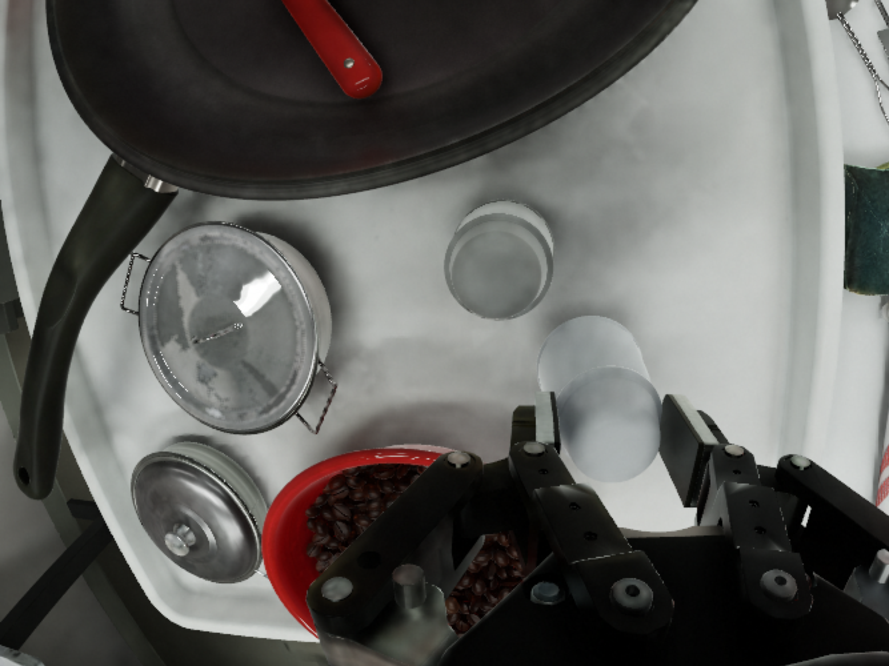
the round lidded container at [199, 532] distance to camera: 24 cm.
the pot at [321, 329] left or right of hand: Left.
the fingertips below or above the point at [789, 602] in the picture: Above.
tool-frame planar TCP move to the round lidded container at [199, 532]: Left by 21 cm and down by 10 cm.
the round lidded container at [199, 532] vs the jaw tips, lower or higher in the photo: Lower.
